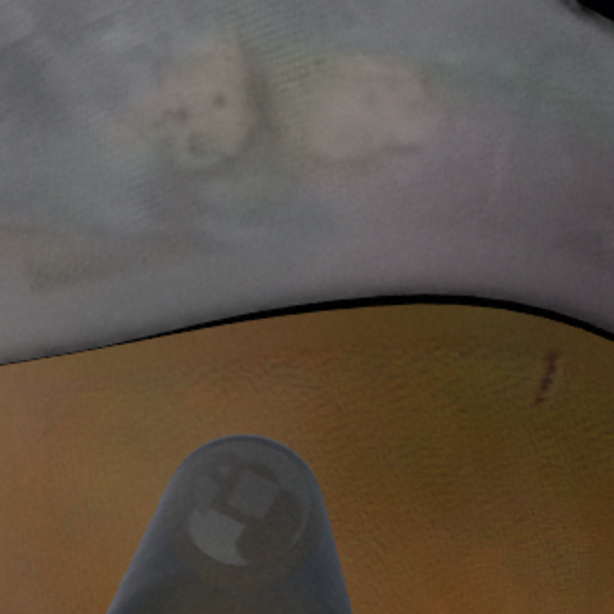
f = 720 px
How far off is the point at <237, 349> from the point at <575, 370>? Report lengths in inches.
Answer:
6 inches
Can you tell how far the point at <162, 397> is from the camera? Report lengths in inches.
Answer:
13 inches
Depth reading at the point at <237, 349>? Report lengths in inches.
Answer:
13 inches
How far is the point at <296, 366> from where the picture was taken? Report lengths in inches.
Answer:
13 inches
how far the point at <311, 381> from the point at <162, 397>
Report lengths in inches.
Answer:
3 inches
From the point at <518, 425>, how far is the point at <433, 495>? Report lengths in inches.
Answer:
2 inches
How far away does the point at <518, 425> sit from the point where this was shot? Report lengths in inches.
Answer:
13 inches
